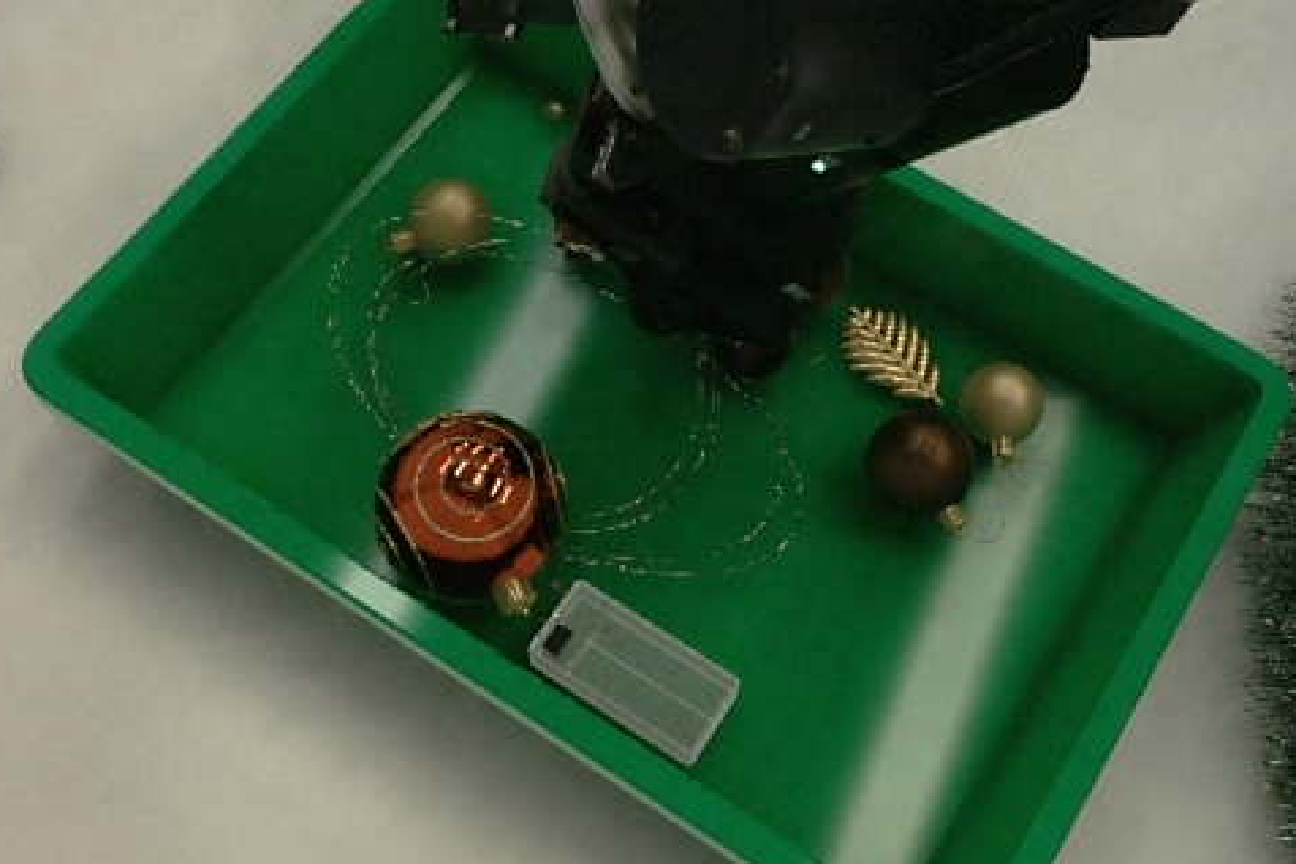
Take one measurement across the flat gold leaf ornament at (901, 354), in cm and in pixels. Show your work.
Real size ≈ 3.5 cm
Edges: (847, 341), (937, 364)
Apparent size = √((937 - 847)² + (364 - 341)²) = 93 px
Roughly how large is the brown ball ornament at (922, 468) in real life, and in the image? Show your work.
Real size ≈ 3.9 cm
Edges: (906, 518), (941, 413)
Apparent size = √((941 - 906)² + (518 - 413)²) = 111 px
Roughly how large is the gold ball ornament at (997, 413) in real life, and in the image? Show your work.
Real size ≈ 3.0 cm
Edges: (974, 437), (1033, 378)
Apparent size = √((1033 - 974)² + (437 - 378)²) = 83 px
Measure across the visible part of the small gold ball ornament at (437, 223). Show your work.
Real size ≈ 3.2 cm
Edges: (410, 206), (483, 251)
Apparent size = √((483 - 410)² + (251 - 206)²) = 86 px
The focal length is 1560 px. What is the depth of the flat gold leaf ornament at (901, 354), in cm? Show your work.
Distance from the camera = focal length × real size / apparent size = 1560 × 3.5 / 93 = 58.7 cm
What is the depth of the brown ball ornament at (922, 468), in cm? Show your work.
Distance from the camera = focal length × real size / apparent size = 1560 × 3.9 / 111 = 54.8 cm
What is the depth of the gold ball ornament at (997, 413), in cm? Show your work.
Distance from the camera = focal length × real size / apparent size = 1560 × 3.0 / 83 = 56.4 cm
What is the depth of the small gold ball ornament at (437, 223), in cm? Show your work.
Distance from the camera = focal length × real size / apparent size = 1560 × 3.2 / 86 = 58.0 cm
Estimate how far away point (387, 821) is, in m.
0.523
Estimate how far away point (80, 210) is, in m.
0.622
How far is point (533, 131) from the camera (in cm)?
63.6
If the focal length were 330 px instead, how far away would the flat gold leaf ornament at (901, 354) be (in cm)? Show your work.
Distance from the camera = focal length × real size / apparent size = 330 × 3.5 / 93 = 12.4 cm
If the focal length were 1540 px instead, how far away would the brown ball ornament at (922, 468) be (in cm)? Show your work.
Distance from the camera = focal length × real size / apparent size = 1540 × 3.9 / 111 = 54.1 cm
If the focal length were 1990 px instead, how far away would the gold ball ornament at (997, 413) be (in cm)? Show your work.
Distance from the camera = focal length × real size / apparent size = 1990 × 3.0 / 83 = 71.9 cm
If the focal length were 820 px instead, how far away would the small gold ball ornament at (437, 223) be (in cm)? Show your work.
Distance from the camera = focal length × real size / apparent size = 820 × 3.2 / 86 = 30.5 cm
